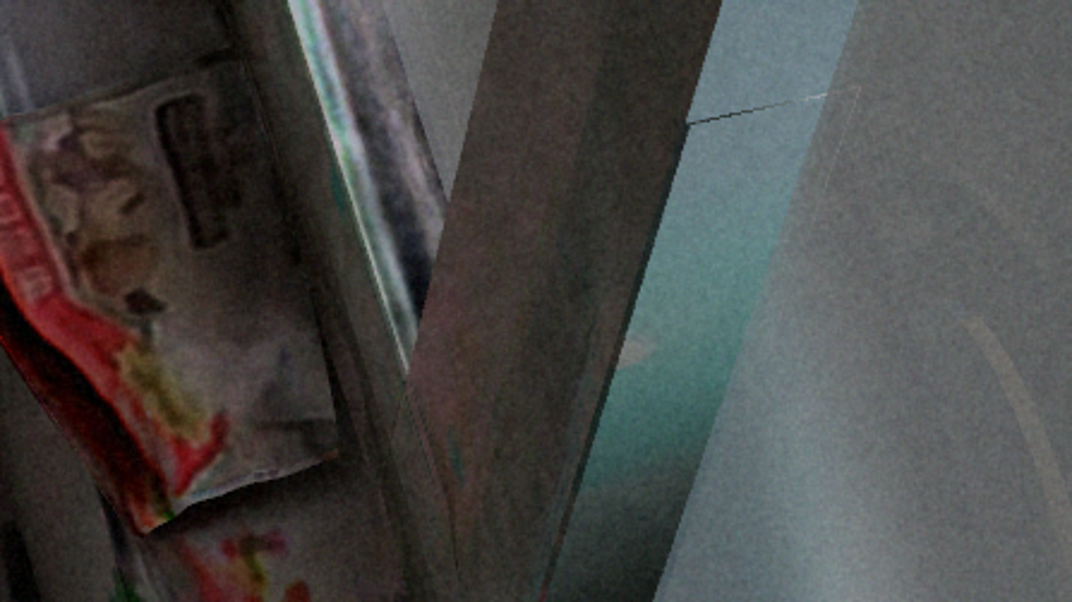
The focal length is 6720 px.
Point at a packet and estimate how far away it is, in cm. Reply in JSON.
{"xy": [128, 312], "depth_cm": 212.8}
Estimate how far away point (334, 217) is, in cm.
209.0
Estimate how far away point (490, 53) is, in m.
1.842
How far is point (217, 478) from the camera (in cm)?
209.9
